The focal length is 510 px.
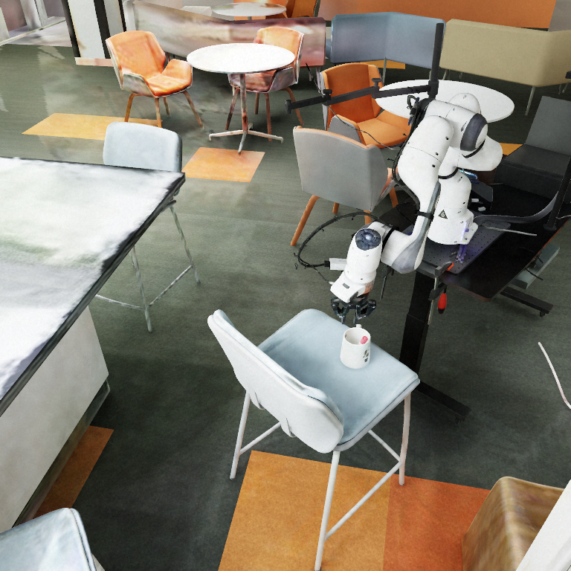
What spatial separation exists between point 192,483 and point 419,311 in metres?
1.131

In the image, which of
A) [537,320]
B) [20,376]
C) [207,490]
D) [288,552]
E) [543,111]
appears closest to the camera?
[20,376]

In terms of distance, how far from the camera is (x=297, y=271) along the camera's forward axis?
10.357 feet

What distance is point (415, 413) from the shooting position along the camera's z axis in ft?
7.523

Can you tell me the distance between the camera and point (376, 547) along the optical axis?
1822mm

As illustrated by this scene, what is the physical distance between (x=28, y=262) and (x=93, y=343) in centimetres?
70.0

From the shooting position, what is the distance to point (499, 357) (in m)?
2.568

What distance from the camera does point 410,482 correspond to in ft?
6.643

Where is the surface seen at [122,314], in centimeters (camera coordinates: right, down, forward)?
(-90.2, 15.8, 283.9)

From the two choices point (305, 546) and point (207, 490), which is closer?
point (305, 546)

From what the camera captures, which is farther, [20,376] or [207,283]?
[207,283]

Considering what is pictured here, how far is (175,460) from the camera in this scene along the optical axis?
6.903 ft

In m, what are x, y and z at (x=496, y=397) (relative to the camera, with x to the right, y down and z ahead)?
(0.971, 0.516, 2.367)

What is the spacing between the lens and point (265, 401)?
4.926 feet

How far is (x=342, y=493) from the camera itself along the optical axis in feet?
6.522

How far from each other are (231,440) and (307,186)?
159.3 centimetres

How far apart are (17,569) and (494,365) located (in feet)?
7.027

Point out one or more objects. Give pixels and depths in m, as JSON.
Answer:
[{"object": "white mug", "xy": [352, 350], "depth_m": 1.643}, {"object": "blue grey chair", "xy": [282, 379], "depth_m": 1.267}]
